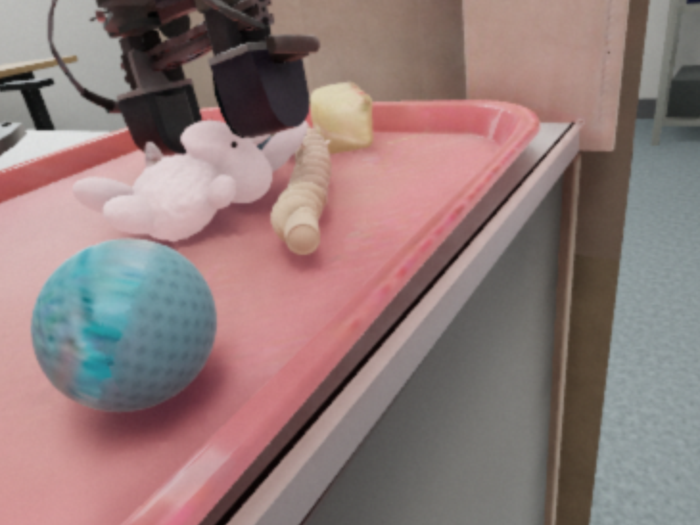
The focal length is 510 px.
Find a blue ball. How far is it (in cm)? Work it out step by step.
Location: (96, 347)
Edges: (123, 239), (123, 411)
Span in the image = 411 − 239 = 172 px
True span ≈ 3.9 cm
Depth = focal length × true span ÷ span in the image = 510 × 3.9 ÷ 172 = 11.6 cm
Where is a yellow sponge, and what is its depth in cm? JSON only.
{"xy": [351, 104], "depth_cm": 28.9}
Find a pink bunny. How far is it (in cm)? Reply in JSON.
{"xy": [160, 209], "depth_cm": 20.7}
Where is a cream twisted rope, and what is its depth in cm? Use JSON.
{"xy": [303, 215], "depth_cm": 18.0}
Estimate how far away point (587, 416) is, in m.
0.42
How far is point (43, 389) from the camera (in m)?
0.14
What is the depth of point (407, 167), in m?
0.26
